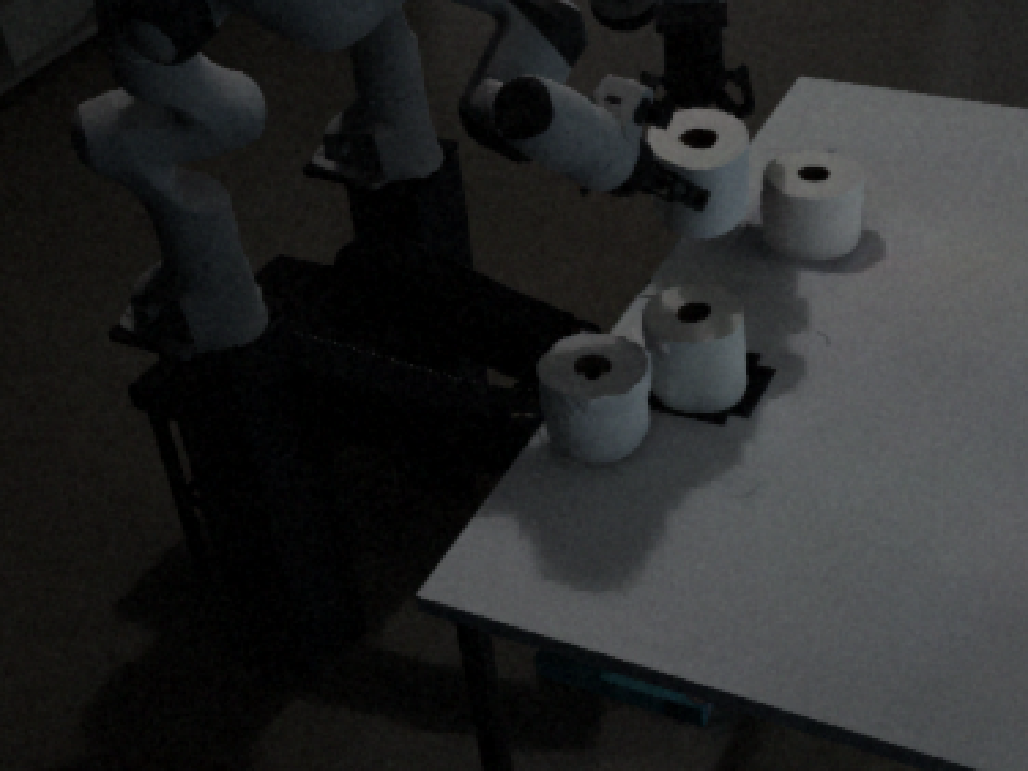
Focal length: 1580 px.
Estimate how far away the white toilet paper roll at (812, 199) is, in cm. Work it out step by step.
Physical span ≈ 15.7 cm
Endpoints: (812, 150), (812, 259)
Apparent span = 259 - 150 = 109 px
Depth = focal length × physical span / apparent span = 1580 × 15.7 / 109 = 227.6 cm
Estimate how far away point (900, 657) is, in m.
1.622
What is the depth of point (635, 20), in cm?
212.0
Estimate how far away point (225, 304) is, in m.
2.235
